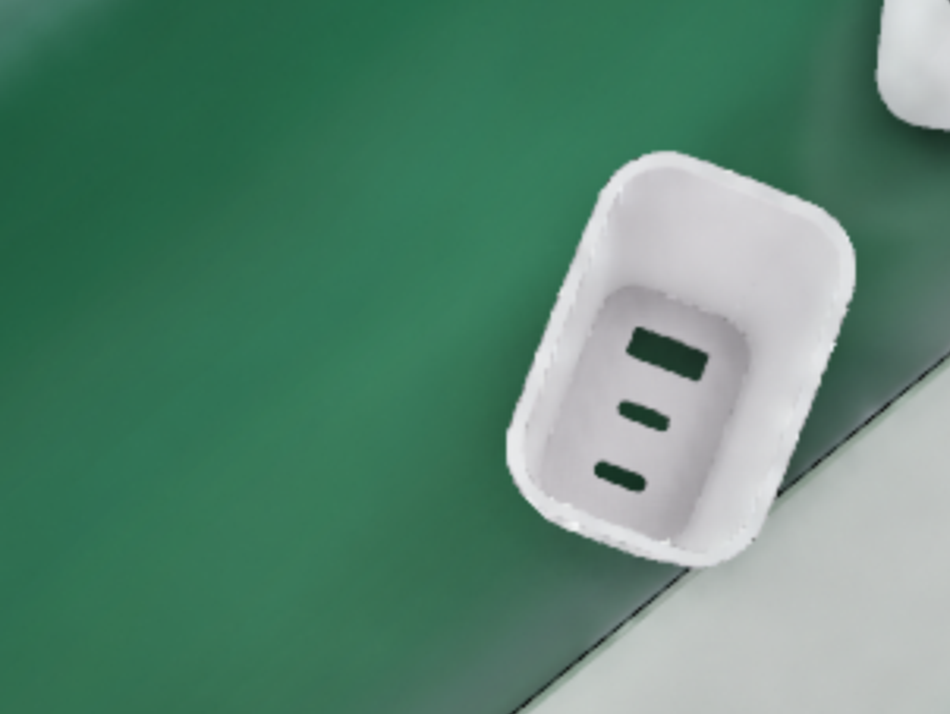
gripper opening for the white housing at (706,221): 1.2 in.
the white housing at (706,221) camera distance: 5.5 in.
